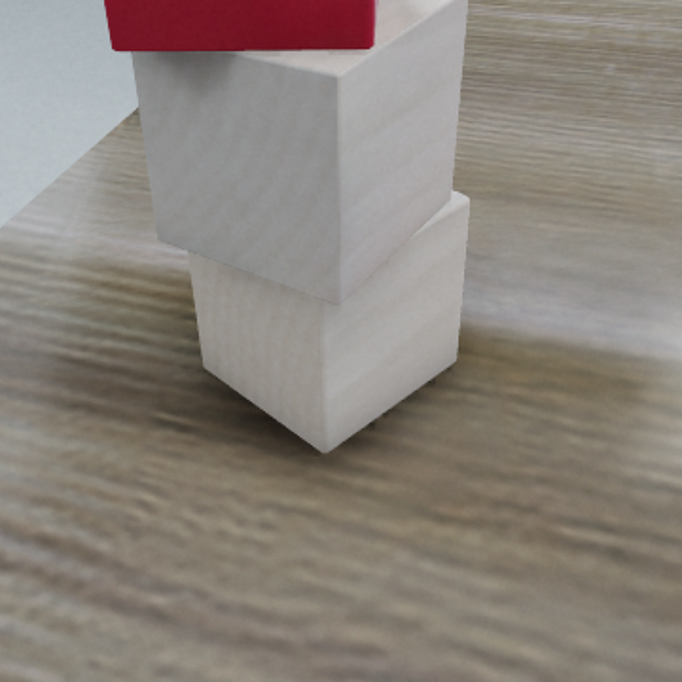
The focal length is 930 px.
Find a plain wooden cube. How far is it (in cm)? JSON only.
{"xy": [377, 148], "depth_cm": 10.7}
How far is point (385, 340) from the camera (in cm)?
13.3
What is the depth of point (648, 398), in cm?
14.1
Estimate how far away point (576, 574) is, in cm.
11.8
